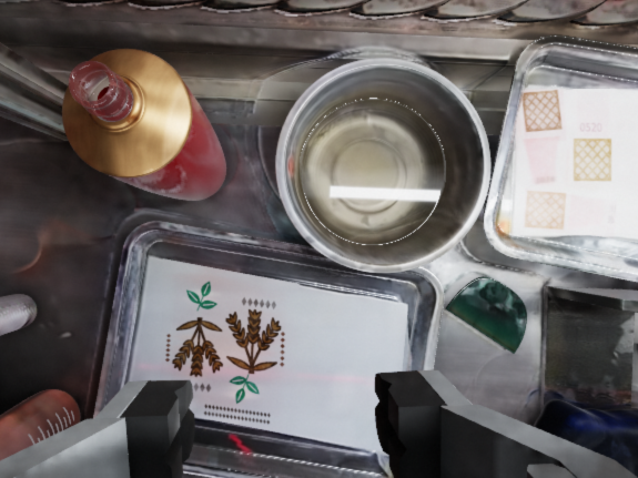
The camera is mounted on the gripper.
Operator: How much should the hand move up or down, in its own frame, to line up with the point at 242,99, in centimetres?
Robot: up by 17.9
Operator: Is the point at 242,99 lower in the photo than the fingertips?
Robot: No
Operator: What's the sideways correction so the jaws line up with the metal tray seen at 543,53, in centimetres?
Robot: right by 25.1
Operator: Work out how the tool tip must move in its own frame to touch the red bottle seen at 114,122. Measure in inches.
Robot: left by 3.7, then up by 3.8, then forward by 4.3
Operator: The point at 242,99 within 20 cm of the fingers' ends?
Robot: No
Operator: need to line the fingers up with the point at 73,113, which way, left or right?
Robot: left
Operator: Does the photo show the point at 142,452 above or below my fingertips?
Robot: Below
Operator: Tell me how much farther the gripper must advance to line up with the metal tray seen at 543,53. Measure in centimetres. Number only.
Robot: 25.5
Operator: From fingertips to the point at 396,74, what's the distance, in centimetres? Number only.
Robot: 33.4
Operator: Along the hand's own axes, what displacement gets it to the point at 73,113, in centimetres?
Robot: left by 12.2, then up by 10.4, then forward by 12.0
